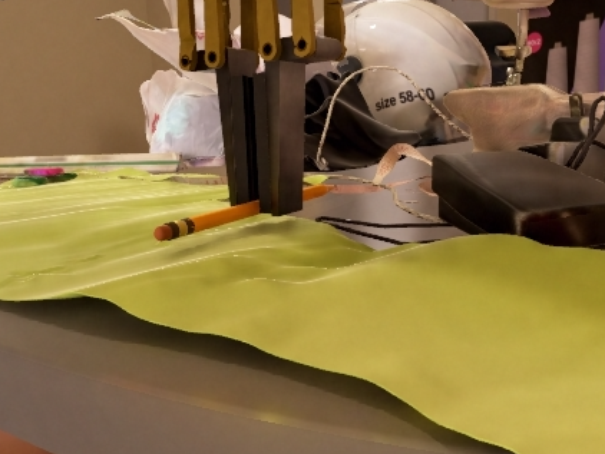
### Give me the direct distance from the white cable at x=318, y=163 to the green handled scissors at x=20, y=182.
About 30.5 cm

### Is it the measuring tape at x=386, y=163 or the green handled scissors at x=20, y=182 that's closer to the camera?
The measuring tape

### From where the camera stands, is the spot at x=334, y=36 or the white cable at x=318, y=163 closer?
The spot at x=334, y=36

### Estimate the camera's range to the spot at x=198, y=60.
About 26.6 cm

